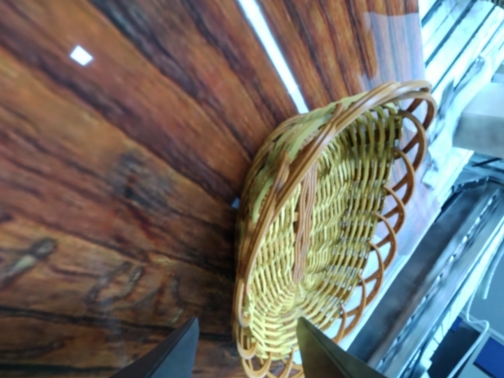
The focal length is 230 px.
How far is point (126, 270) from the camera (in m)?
0.109
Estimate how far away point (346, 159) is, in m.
0.160
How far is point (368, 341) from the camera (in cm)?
39.8
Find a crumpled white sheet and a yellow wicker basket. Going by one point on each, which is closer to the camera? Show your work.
Crumpled white sheet: at (441, 151), depth ≈ 26.7 cm
Yellow wicker basket: at (284, 173), depth ≈ 8.5 cm
Depths: 8.5 < 26.7
Answer: yellow wicker basket
